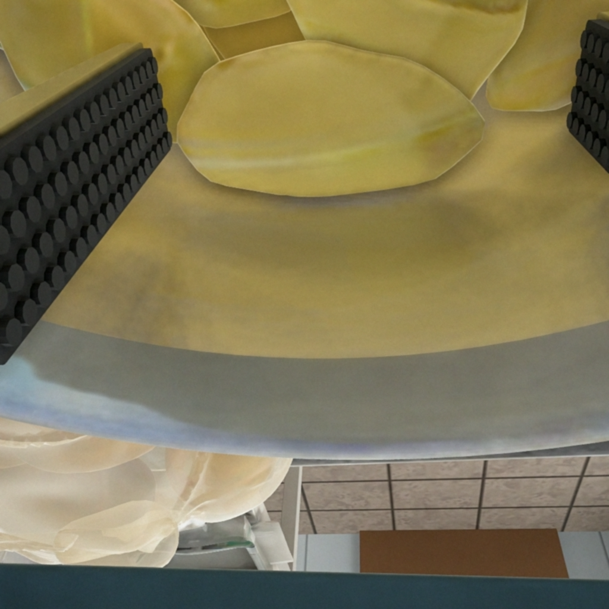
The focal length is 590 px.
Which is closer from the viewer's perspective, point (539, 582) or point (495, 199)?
point (539, 582)

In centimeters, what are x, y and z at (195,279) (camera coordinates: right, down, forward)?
(-2.4, -0.6, 12.9)

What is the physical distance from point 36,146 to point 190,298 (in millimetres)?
56

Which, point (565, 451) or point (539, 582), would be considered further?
point (565, 451)

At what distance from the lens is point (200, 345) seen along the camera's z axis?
0.385ft

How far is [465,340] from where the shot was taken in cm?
11.2

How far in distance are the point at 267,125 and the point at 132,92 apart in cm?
3.7

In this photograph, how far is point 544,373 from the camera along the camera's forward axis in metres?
0.10

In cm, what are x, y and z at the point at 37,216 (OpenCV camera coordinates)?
(-3.2, -1.1, 7.2)

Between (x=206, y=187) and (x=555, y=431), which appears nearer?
(x=555, y=431)

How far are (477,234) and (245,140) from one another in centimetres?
5.7

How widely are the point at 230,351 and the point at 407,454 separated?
0.129ft

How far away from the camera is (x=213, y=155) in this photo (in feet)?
0.47

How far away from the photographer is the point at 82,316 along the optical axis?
0.381 ft

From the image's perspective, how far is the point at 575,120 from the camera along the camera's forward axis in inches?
4.32

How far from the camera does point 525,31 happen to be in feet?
0.41

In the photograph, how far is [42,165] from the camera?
0.239 feet
